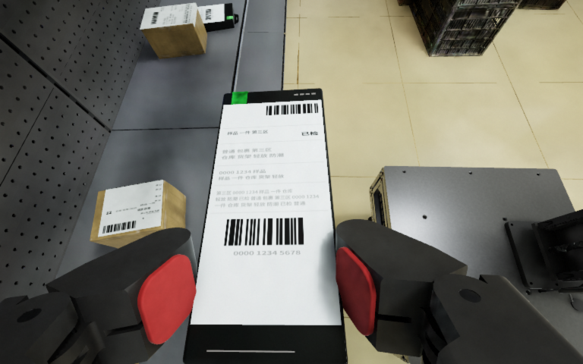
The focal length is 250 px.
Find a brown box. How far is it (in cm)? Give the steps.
Location: (171, 22)
Edges: (144, 34), (204, 27)
Span in pixels = √((204 - 144)² + (34 - 27)²) = 60 px
Physical span ≈ 15.4 cm
Distance = focal length · physical span / span in pixels = 250 · 15.4 / 60 = 64.2 cm
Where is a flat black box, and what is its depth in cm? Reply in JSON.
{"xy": [222, 15], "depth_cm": 72.5}
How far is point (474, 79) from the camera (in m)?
1.450
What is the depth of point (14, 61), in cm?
40.8
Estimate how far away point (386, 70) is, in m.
1.498
